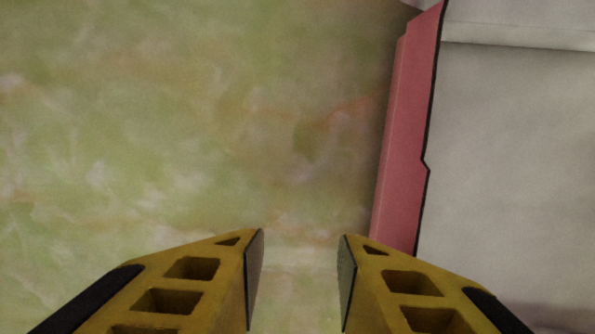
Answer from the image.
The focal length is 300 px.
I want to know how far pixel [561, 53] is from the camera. 120 millimetres
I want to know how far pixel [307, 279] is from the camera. 153 millimetres
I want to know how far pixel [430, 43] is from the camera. 82 millimetres
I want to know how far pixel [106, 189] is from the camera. 153 millimetres
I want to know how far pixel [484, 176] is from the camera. 132 millimetres
